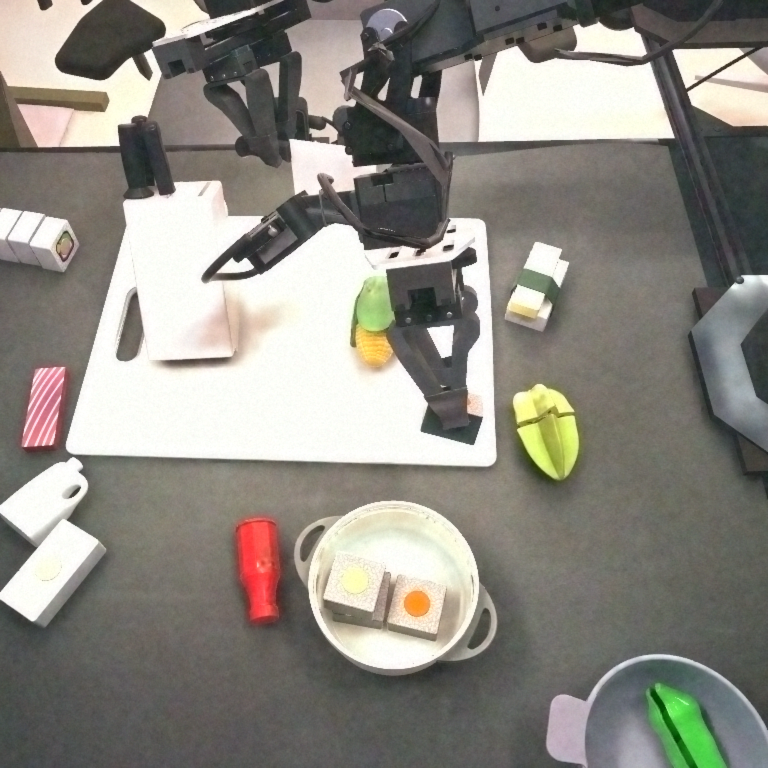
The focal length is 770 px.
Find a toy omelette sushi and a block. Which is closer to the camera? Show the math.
Toy omelette sushi: pixel (541, 270), depth ≈ 69.3 cm
Block: pixel (419, 614), depth ≈ 54.3 cm
Compare the depths: 54.3 < 69.3
Closer to the camera: block
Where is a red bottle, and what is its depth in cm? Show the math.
Position in the image: (256, 574)
Opposite edges: (255, 519), (264, 623)
Size in pixels = √((264 - 255)² + (623 - 519)²) = 104 px
Physical size ≈ 7.6 cm
Depth = focal length × physical size / size in pixels = 770 × 7.6 / 104 = 56.3 cm
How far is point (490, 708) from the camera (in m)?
0.54
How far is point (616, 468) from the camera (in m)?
0.63
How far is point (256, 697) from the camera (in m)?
0.54
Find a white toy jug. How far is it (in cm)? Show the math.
Position in the image: (35, 516)
Opposite edges: (15, 530), (82, 465)
Size in pixels = √((82 - 15)² + (530 - 465)²) = 93 px
Physical size ≈ 7.0 cm
Depth = focal length × physical size / size in pixels = 770 × 7.0 / 93 = 58.0 cm
